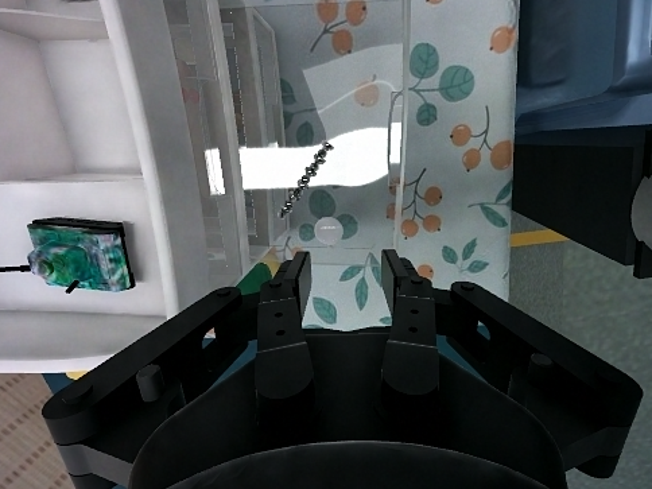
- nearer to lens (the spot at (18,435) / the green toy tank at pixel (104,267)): The green toy tank at pixel (104,267)
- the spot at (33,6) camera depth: 5.2 inches
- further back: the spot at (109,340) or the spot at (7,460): The spot at (7,460)
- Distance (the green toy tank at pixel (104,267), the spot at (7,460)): 28.2 inches
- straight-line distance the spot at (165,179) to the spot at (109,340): 3.7 inches
